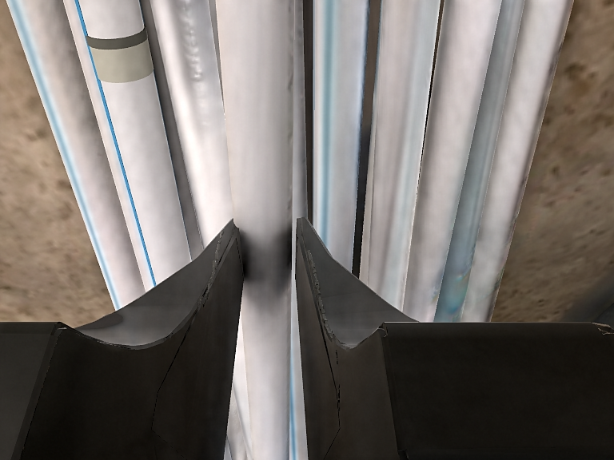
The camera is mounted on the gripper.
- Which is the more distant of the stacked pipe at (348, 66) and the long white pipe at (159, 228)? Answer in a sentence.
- In terms of distance to the camera, between the stacked pipe at (348, 66) and the long white pipe at (159, 228) the larger belongs to the long white pipe.
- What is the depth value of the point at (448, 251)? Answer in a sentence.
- The distance from the camera to the point at (448, 251) is 21.7cm.
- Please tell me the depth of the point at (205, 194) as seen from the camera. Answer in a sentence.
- The point at (205, 194) appears at a camera distance of 18.3cm.
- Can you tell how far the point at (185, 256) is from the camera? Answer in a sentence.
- The estimated depth of the point at (185, 256) from the camera is 20.1cm.
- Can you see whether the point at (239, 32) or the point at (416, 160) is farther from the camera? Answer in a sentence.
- Depth comparison of the point at (239, 32) and the point at (416, 160): the farther is the point at (416, 160).
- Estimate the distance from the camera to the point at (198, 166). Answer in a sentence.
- The distance between the lens and the point at (198, 166) is 17.5cm.
